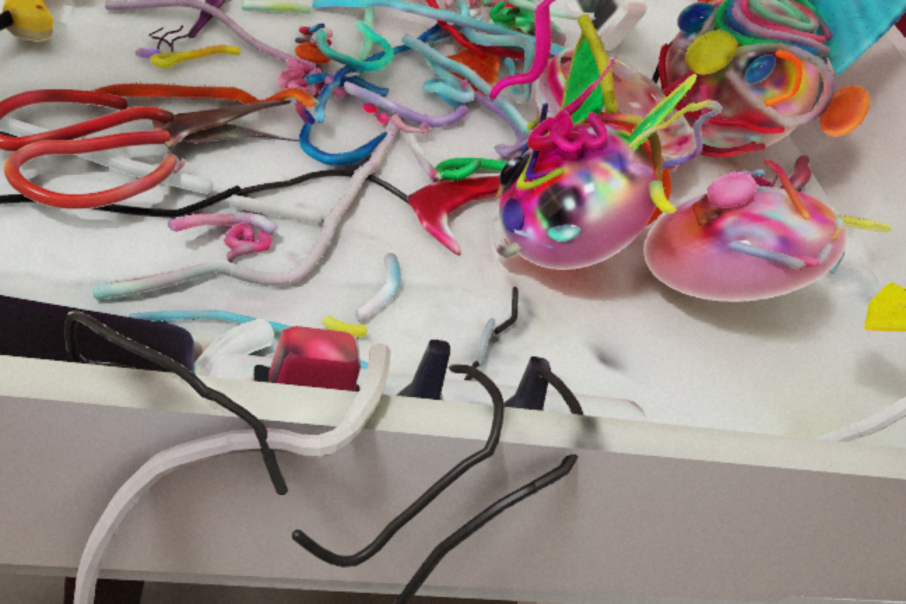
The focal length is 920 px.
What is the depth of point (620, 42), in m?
0.679
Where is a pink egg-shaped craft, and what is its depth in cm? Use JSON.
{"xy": [752, 231], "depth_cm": 44.5}
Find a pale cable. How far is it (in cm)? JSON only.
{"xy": [213, 446], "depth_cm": 26.5}
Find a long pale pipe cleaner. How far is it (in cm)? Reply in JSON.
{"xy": [140, 287], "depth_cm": 40.3}
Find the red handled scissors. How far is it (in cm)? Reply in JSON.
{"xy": [171, 134], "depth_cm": 46.7}
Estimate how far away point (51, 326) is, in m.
0.375
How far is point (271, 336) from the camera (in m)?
0.401
